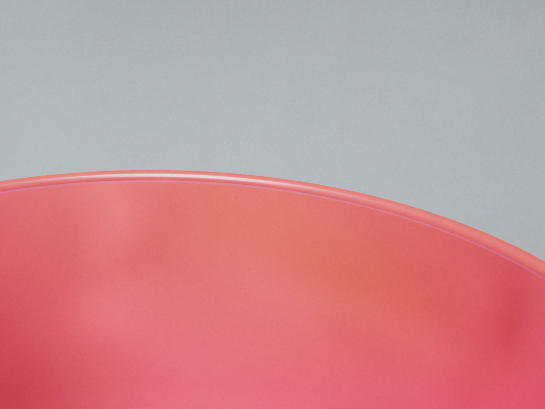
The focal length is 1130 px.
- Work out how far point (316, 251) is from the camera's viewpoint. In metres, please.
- It's roughly 0.117 metres from the lens.
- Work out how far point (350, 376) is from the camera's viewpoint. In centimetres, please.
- 12.0 centimetres or so.
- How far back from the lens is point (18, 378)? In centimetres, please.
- Estimated at 12.2 centimetres.
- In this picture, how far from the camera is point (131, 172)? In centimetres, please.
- I'd say 11.8 centimetres.
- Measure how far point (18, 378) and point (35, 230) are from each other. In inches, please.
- Looks like 0.7 inches.
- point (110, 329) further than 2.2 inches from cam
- yes
